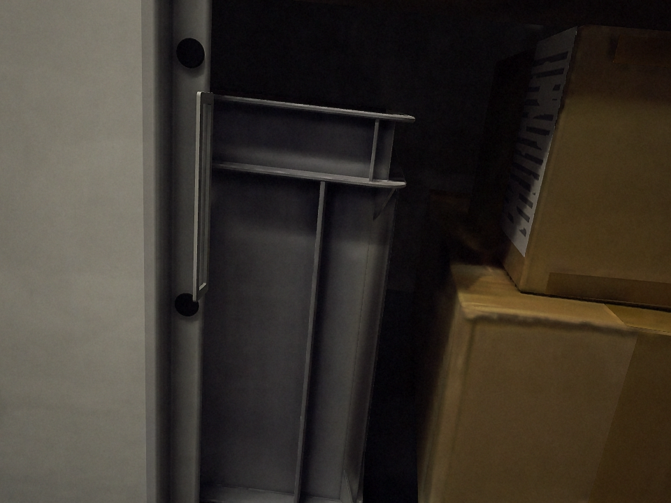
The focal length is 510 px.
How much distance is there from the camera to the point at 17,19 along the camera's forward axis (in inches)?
10.58

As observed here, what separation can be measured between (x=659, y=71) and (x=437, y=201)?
0.40m

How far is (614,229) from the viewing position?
0.36 metres

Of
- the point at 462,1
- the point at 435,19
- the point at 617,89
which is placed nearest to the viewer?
the point at 617,89

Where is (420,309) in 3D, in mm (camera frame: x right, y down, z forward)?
(117, 79, 690)

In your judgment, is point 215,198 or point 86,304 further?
point 215,198

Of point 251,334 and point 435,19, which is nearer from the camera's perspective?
point 251,334

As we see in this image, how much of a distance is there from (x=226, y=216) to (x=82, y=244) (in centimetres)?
9.0

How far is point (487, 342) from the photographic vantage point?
0.36m

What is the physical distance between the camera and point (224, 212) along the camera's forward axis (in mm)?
350

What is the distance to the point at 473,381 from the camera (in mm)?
367

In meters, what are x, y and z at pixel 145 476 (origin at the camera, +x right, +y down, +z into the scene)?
(-0.127, 0.151, 0.344)

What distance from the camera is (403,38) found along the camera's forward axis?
85.2 centimetres

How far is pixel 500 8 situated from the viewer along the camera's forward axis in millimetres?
710

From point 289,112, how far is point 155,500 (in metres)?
0.28

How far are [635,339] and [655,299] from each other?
5.6cm

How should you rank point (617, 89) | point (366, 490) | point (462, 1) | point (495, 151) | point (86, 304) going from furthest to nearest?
1. point (462, 1)
2. point (495, 151)
3. point (366, 490)
4. point (617, 89)
5. point (86, 304)

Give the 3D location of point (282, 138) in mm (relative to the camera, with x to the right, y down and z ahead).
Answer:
(-34, -73, 328)

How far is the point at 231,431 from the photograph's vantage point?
40.0 cm

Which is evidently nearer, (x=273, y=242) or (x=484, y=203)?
(x=273, y=242)

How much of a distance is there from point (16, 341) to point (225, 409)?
15.1 cm

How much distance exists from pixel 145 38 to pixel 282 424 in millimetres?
283

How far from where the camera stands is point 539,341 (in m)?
0.35
